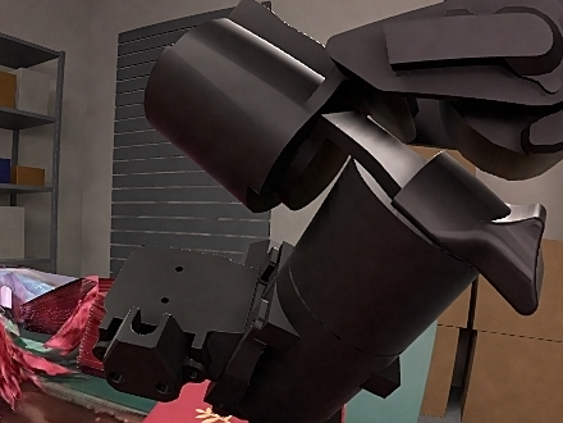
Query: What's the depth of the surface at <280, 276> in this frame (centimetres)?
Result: Roughly 17.3 cm.
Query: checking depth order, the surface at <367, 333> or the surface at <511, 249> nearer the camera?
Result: It looks like the surface at <511, 249> is nearer.
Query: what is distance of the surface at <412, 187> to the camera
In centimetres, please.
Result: 13.4 cm, roughly.
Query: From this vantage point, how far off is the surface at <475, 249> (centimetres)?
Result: The surface at <475, 249> sits about 12.9 cm away.
